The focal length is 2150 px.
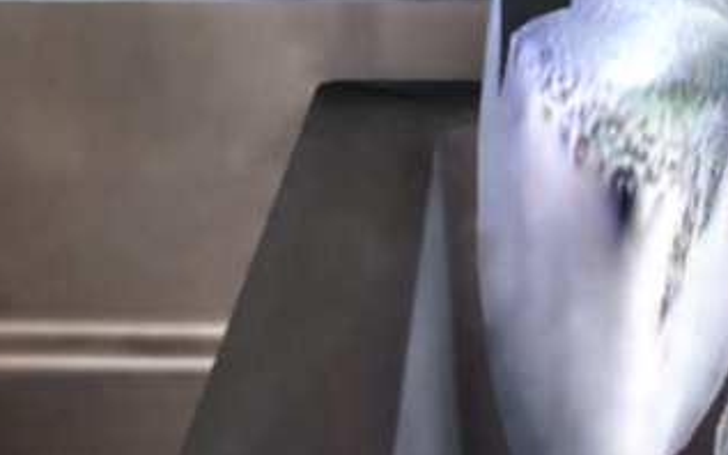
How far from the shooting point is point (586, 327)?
209mm

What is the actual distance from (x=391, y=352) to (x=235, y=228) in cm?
12.7

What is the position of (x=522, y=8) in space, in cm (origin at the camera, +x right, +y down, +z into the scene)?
(1.7, -2.4, 23.3)

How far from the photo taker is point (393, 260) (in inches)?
9.86

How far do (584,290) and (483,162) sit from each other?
51 millimetres

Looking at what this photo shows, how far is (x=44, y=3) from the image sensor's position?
338 mm

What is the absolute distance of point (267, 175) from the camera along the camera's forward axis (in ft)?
1.13

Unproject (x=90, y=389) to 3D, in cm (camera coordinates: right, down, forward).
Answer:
(-4.4, 2.6, 34.8)

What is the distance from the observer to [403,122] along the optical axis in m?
0.31

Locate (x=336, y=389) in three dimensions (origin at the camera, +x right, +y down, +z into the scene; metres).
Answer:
(-0.003, 0.016, 0.213)

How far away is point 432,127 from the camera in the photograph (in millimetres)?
307

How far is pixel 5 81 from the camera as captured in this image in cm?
34.2

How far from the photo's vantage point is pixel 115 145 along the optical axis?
1.128 feet

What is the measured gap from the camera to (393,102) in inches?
12.64
